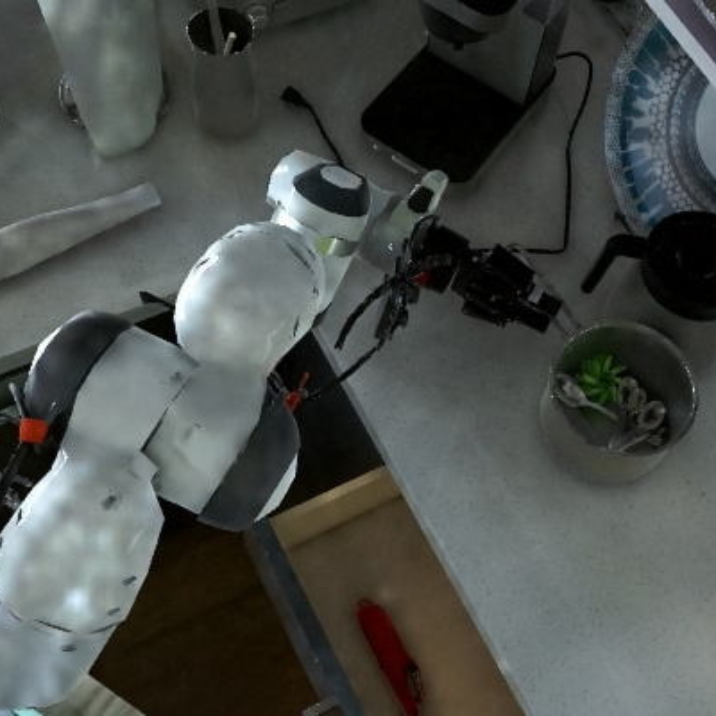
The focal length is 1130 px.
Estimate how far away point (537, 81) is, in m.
1.53
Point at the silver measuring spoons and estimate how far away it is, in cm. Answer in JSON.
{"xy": [630, 400], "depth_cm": 137.4}
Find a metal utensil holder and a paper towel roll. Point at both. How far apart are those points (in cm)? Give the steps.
Metal utensil holder: pixel (235, 110), depth ~ 144.8 cm
Paper towel roll: pixel (99, 51), depth ~ 134.5 cm
Difference in the image plane ~ 15.0 cm
Depth difference = 144.8 - 134.5 = 10.3 cm
Straight-line distance = sqrt(difference in the image plane**2 + depth difference**2) = sqrt(15.0**2 + 10.3**2) = 18.2 cm
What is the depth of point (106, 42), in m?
1.33
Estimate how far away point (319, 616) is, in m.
1.39
